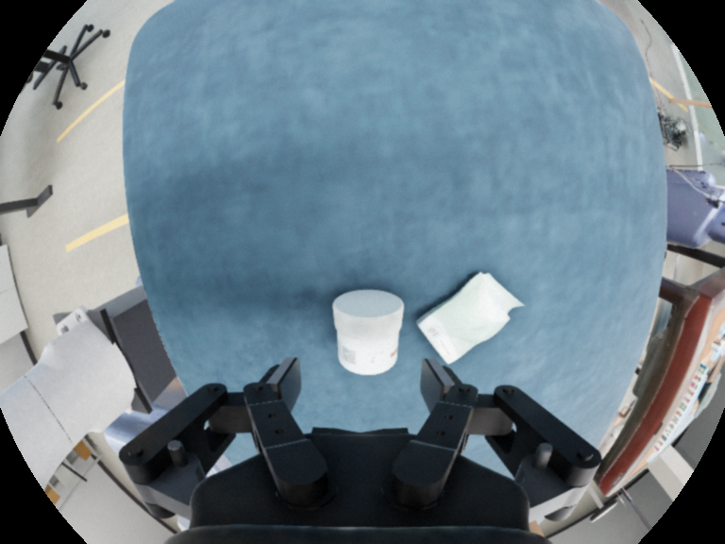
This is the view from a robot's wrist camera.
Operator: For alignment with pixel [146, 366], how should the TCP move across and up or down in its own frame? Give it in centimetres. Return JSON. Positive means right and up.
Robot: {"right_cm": -31.8, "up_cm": -9.0}
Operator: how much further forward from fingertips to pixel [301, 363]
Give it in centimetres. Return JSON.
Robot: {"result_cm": 10.2}
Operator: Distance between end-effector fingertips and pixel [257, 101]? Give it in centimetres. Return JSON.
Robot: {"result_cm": 22.4}
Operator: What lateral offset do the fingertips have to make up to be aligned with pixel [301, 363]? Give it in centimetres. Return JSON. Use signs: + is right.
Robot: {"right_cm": -5.8}
